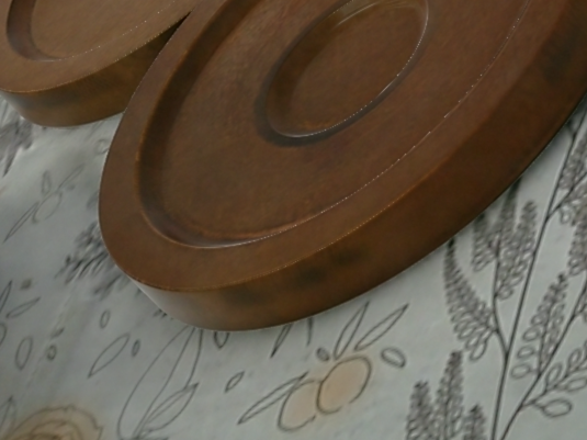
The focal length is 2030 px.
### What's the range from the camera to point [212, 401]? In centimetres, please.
33.0 centimetres

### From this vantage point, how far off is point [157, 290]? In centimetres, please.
34.2 centimetres

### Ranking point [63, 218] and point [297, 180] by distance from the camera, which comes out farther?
point [63, 218]

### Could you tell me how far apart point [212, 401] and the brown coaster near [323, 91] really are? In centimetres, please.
6.4 centimetres

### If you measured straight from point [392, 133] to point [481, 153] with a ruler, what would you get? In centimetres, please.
2.4 centimetres

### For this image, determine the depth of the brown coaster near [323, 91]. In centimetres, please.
36.3 centimetres

